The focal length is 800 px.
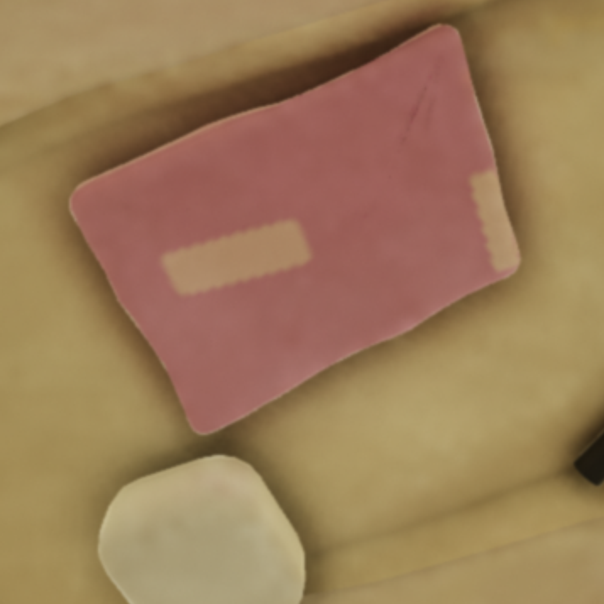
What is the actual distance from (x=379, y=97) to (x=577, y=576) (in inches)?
4.38

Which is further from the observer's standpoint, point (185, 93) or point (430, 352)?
point (430, 352)

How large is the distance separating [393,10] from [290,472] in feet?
0.340

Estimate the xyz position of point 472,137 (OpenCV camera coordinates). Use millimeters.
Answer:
(32, -31, 151)

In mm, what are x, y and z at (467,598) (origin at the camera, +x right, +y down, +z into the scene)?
(38, 68, 179)

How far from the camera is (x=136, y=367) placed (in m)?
0.178

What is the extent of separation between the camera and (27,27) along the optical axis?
10.8 cm

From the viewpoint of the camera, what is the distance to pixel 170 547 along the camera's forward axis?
16.9 cm

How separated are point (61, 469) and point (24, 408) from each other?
1.7 cm

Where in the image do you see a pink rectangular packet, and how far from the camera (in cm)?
(207, 227), 15.6 cm

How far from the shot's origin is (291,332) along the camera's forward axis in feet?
0.539

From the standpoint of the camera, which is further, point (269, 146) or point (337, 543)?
point (337, 543)

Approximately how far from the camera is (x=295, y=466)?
187 mm

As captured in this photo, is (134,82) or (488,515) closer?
(134,82)

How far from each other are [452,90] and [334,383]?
68 mm

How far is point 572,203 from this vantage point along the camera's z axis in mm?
167

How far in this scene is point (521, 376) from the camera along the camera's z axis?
0.180 m

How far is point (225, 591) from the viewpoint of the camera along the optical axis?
173 mm

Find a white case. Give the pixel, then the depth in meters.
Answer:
(227,552), 0.169 meters
